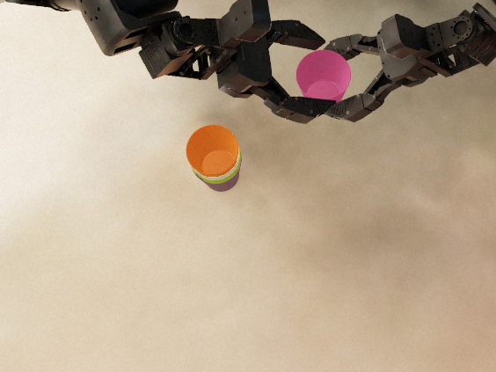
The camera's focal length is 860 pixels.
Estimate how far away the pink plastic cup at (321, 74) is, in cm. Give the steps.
Physical span ≈ 8.1 cm
Endpoints: (296, 70), (350, 79)
Apparent span = √((350 - 296)² + (79 - 70)²) = 55 px
Depth = focal length · physical span / apparent span = 860 · 8.1 / 55 = 126.7 cm
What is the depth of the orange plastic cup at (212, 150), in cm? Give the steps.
Physical span ≈ 8.4 cm
Endpoints: (185, 150), (238, 150)
Apparent span = 238 - 185 = 53 px
Depth = focal length · physical span / apparent span = 860 · 8.4 / 53 = 136.3 cm
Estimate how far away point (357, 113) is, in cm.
124.7
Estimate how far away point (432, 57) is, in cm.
122.3
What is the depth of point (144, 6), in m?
1.104
